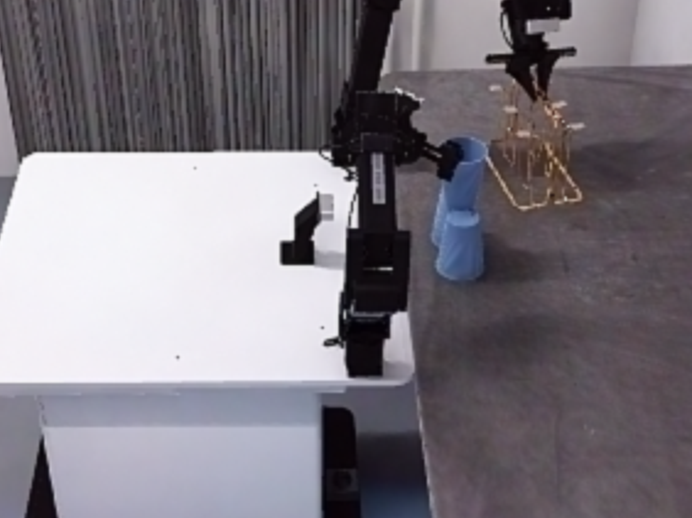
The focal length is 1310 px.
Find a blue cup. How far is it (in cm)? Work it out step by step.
Pixel: (452, 263)
Edges: (460, 211), (460, 281)
Size in the image = 281 − 211 = 70 px
Actual size ≈ 12.3 cm
Depth = focal length × actual size ÷ size in the image = 1310 × 12.3 ÷ 70 = 230.2 cm
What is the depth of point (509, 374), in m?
2.069
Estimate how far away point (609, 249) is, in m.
2.331
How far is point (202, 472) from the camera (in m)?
2.352
